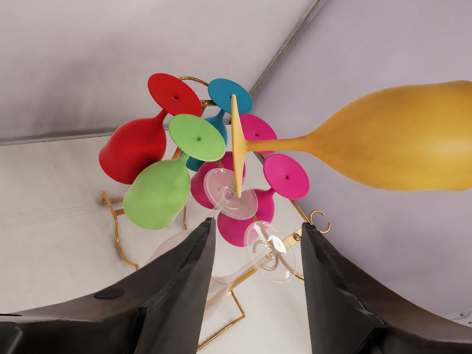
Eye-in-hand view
<question>Under 0.4 meters from my fingertips to the pink wine glass located at (281,165)? Answer yes or no.</question>
<answer>Yes.</answer>
<question>Quick one: lateral offset from the jaws to the red wine glass located at (127,159)?</question>
<answer>Left: 0.20 meters.</answer>
<question>The gripper tips — how far from the yellow wine glass located at (456,127)?</question>
<answer>Roughly 0.14 meters.</answer>
<question>Is the green wine glass located at (167,183) less than 0.4 meters from where the fingers end? Answer yes or no.</question>
<answer>Yes.</answer>
<question>how much further does the gripper need to advance to be level with the red wine glass located at (127,159)</question>
<answer>Roughly 0.20 meters.</answer>
